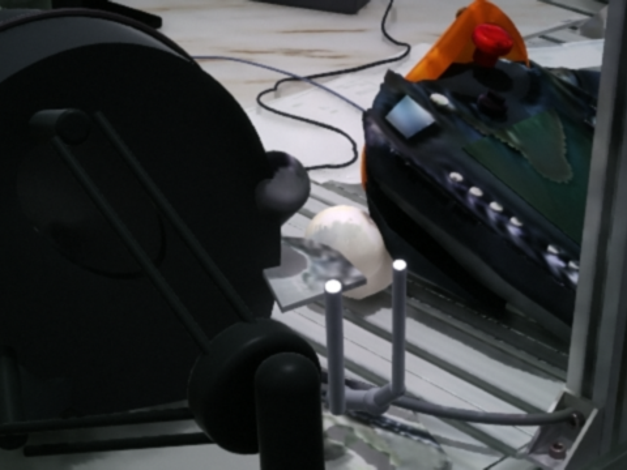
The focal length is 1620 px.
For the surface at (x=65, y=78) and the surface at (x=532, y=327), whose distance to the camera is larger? the surface at (x=532, y=327)
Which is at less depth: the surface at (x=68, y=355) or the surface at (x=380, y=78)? the surface at (x=68, y=355)
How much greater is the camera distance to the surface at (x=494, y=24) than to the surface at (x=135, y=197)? 28.1 cm
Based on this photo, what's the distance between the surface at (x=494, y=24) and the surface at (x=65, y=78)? 44.3 cm
